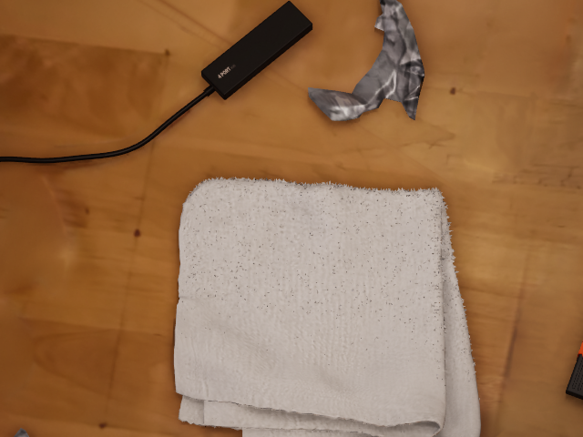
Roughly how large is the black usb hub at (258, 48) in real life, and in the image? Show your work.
Actual span ≈ 9.3 cm
Opposite edges: (212, 86), (302, 13)
Apparent span = √((302 - 212)² + (86 - 13)²) = 116 px
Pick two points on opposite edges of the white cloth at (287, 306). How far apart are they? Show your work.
Actual span ≈ 21.5 cm
Opposite edges: (176, 306), (465, 306)
Apparent span = 465 - 176 = 289 px
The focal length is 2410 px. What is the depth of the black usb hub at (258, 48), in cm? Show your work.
Depth = focal length × actual span / apparent span = 2410 × 9.3 / 116 = 193.2 cm
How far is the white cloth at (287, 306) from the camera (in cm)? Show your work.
Depth = focal length × actual span / apparent span = 2410 × 21.5 / 289 = 179.3 cm
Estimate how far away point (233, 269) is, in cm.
180.4
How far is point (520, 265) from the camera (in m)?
1.818
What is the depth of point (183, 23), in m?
1.893
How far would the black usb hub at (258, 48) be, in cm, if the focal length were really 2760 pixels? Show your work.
Depth = focal length × actual span / apparent span = 2760 × 9.3 / 116 = 221.3 cm
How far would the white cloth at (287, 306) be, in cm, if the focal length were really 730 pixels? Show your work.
Depth = focal length × actual span / apparent span = 730 × 21.5 / 289 = 54.3 cm
